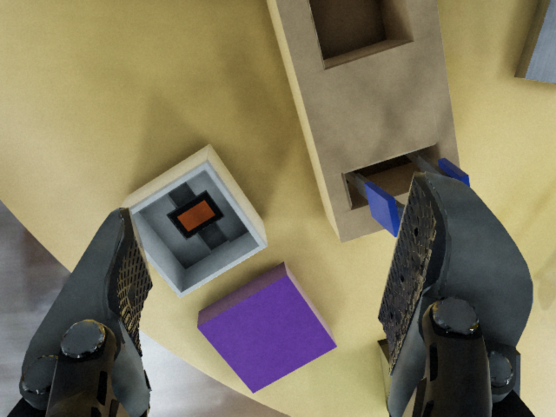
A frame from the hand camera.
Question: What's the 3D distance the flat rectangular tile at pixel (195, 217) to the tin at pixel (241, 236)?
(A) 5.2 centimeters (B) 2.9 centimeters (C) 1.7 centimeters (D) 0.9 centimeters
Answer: B

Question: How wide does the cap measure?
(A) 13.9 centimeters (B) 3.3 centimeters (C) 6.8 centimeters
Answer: C

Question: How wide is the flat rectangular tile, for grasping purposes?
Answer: 2.6 centimeters

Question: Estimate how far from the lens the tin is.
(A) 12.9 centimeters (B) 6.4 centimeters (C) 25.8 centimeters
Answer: C

